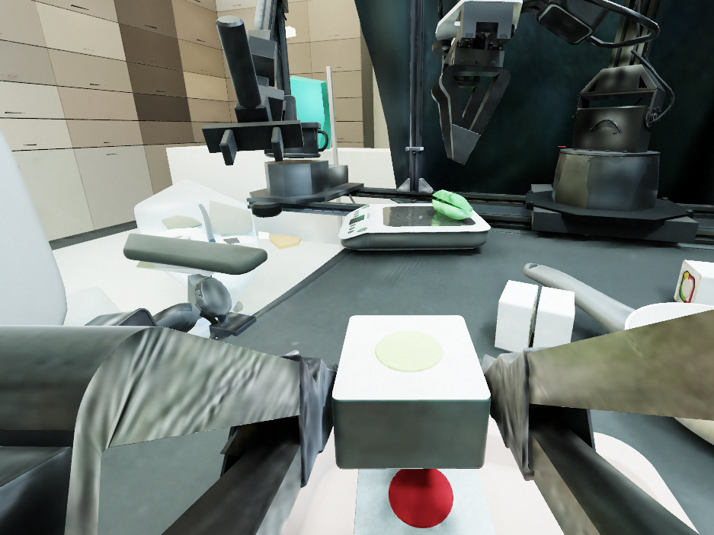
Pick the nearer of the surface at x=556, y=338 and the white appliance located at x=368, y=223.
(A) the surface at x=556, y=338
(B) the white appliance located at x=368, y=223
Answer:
A
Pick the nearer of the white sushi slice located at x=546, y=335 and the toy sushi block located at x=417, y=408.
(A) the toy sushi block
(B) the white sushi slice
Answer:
A
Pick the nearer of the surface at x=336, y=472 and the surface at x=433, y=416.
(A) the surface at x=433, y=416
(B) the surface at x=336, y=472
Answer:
A
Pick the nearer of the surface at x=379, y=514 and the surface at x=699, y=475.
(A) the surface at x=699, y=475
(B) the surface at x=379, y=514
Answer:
B
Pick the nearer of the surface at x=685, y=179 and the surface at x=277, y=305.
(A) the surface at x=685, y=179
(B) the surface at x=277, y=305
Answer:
B
